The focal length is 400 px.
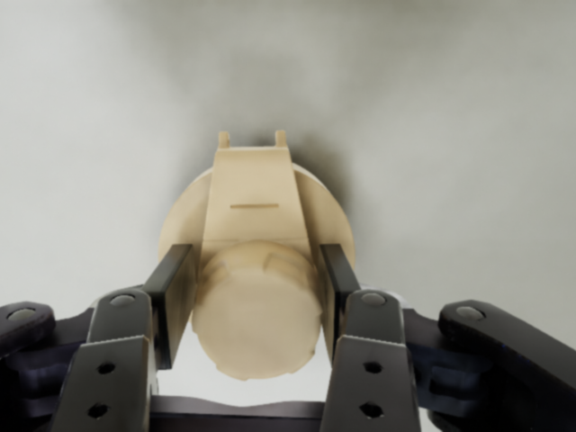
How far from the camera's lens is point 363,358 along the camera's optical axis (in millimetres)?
62

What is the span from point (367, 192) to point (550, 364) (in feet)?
0.325

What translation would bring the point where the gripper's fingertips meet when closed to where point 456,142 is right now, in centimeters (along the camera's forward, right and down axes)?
(1.9, 7.5, -4.6)

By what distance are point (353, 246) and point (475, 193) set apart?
0.059 m

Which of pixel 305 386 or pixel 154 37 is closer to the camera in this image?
pixel 154 37

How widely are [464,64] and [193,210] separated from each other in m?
0.110

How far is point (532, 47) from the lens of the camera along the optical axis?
0.478ft

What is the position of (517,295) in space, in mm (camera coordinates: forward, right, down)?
(174, 97, 34)

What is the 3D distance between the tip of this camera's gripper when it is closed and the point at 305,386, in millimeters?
81

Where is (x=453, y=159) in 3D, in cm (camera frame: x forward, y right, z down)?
(15.7, 6.3, -2.2)

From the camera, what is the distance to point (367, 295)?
0.090 meters

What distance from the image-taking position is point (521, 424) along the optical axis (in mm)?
78

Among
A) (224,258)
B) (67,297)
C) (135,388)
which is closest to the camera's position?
(135,388)

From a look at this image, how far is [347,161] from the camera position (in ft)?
0.514

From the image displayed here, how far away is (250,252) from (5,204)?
11.3 centimetres

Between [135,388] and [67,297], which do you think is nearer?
[135,388]

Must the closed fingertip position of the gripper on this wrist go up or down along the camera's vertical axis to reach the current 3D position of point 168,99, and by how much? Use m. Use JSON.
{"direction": "up", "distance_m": 0.062}

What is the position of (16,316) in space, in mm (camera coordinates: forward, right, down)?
(78, -55, 20)

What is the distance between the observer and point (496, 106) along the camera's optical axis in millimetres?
151

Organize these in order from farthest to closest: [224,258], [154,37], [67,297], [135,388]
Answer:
[67,297] > [154,37] > [224,258] > [135,388]

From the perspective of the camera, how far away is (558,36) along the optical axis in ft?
0.476

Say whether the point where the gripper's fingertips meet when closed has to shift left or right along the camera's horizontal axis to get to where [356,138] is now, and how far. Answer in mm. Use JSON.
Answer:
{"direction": "right", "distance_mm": 37}

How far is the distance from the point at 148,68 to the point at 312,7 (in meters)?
0.063

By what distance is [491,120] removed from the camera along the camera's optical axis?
0.153 metres

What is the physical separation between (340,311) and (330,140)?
0.255 ft

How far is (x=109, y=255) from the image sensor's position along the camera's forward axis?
16.6 cm
